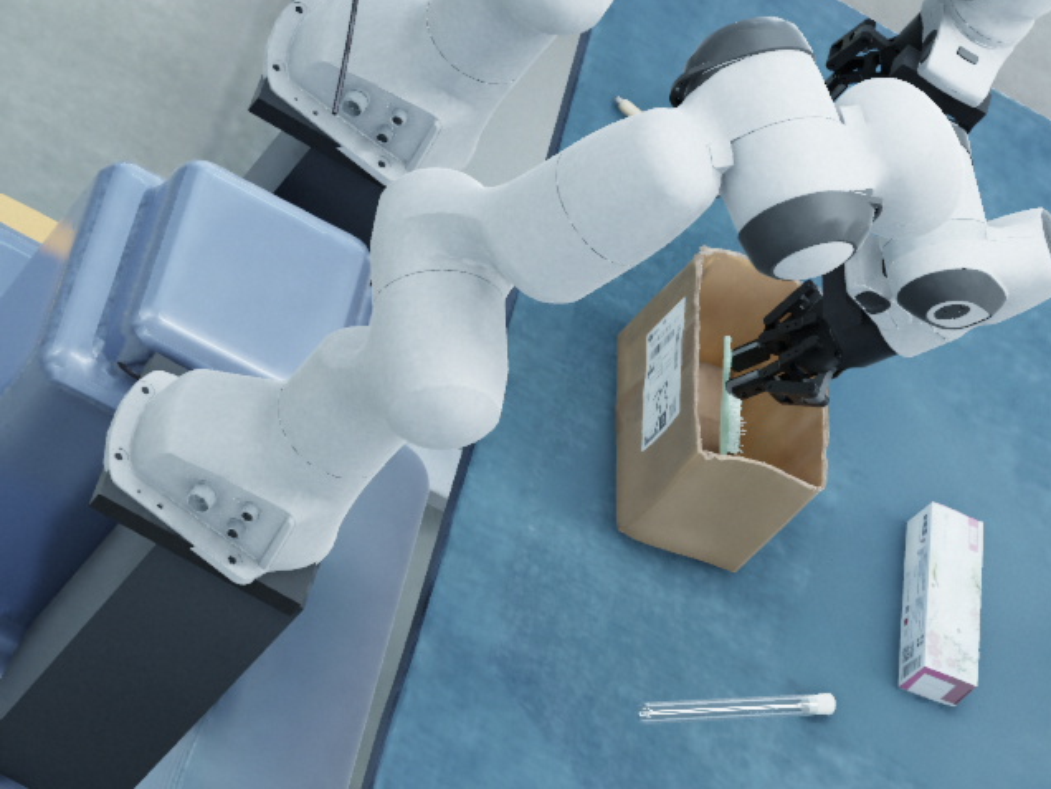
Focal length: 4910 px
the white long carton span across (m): 0.07
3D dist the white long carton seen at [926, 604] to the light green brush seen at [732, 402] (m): 0.27
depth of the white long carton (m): 4.63
